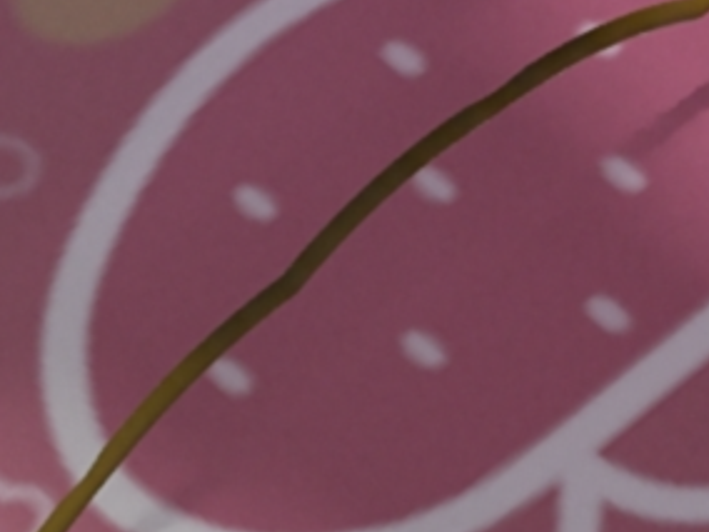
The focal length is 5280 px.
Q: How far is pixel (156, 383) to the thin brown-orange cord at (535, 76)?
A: Straight line: 3.5 centimeters.
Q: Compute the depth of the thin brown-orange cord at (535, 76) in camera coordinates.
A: The depth is 35.8 centimeters.
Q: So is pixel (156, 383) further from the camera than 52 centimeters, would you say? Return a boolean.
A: False
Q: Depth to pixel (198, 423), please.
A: Maybe 36.6 centimeters.
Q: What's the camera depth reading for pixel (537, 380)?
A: Around 36.5 centimeters.
